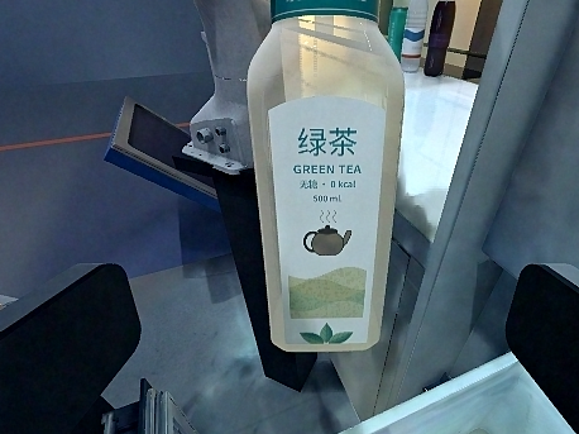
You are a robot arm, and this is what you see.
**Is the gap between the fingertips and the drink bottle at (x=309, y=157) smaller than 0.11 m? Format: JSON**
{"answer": true}

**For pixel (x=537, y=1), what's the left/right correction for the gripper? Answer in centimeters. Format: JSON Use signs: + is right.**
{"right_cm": 13.2}

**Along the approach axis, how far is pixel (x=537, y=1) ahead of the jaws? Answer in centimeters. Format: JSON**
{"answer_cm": 16.6}

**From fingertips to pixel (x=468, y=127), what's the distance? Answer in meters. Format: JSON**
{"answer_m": 0.234}

